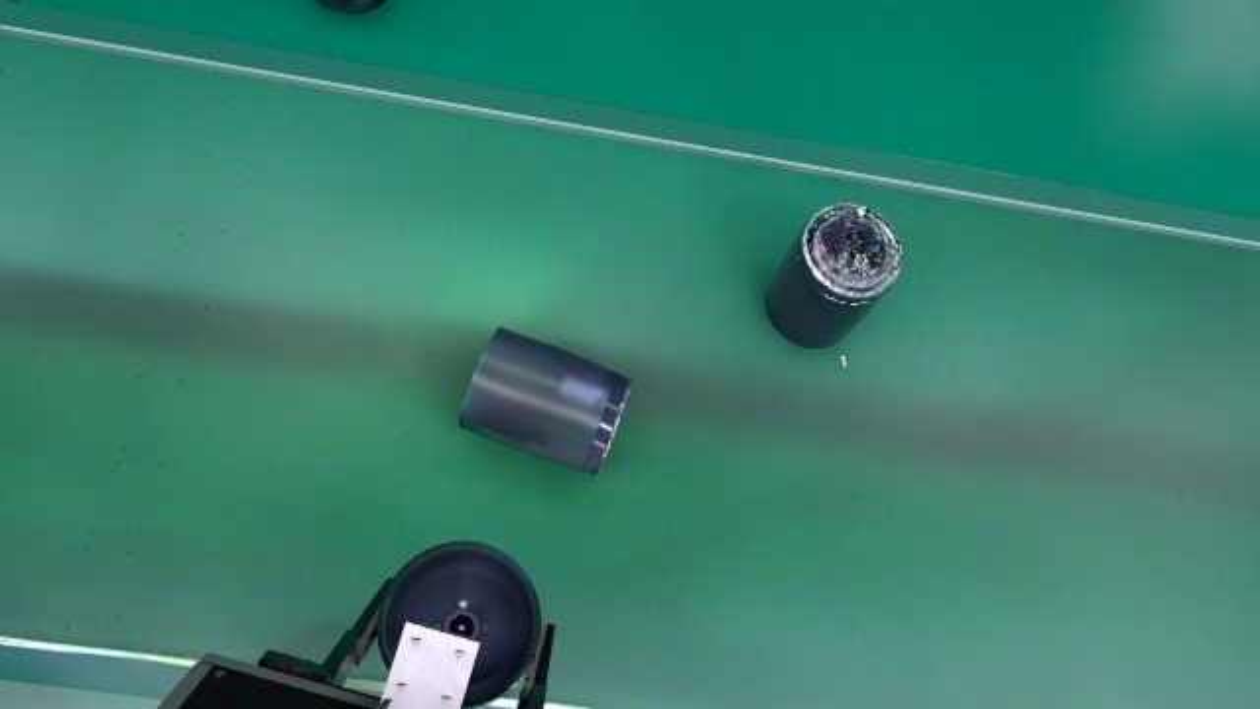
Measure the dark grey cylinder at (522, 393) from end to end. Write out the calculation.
Physical size ≈ 9.1 cm
Edges: (472, 374), (615, 428)
Size in the image = √((615 - 472)² + (428 - 374)²) = 153 px
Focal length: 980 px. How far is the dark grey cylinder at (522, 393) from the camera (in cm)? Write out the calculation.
Depth = focal length × physical size / size in the image = 980 × 9.1 / 153 = 58.3 cm
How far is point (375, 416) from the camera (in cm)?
64.0
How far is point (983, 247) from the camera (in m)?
0.740
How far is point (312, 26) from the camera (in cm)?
72.1
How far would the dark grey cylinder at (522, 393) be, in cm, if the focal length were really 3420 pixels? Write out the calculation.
Depth = focal length × physical size / size in the image = 3420 × 9.1 / 153 = 203.4 cm
